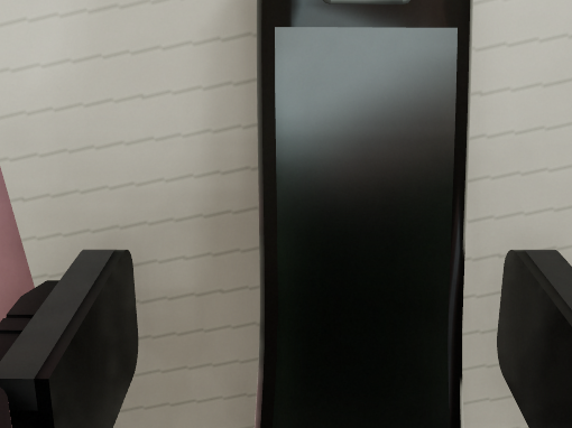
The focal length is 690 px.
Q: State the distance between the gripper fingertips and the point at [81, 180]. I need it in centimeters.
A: 5.0 centimetres.
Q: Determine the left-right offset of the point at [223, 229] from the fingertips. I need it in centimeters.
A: Left by 1.7 centimetres.
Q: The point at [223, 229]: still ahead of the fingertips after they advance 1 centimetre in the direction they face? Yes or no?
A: Yes.
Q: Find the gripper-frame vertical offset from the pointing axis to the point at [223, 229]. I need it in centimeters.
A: Up by 0.5 centimetres.
